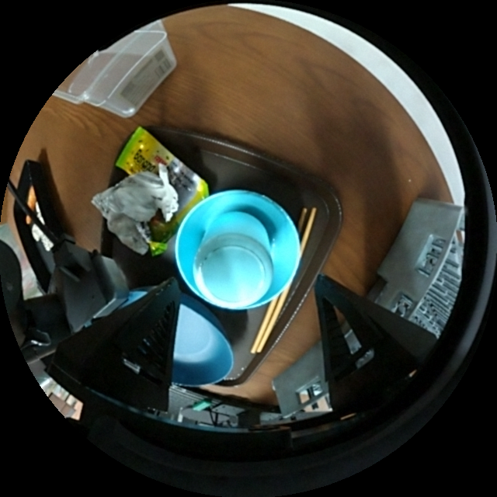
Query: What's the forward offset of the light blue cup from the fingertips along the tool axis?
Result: 2.1 centimeters ahead.
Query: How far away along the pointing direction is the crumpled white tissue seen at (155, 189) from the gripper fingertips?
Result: Around 8.5 centimeters forward.
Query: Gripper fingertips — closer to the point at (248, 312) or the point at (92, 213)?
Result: Closer one's the point at (248, 312).
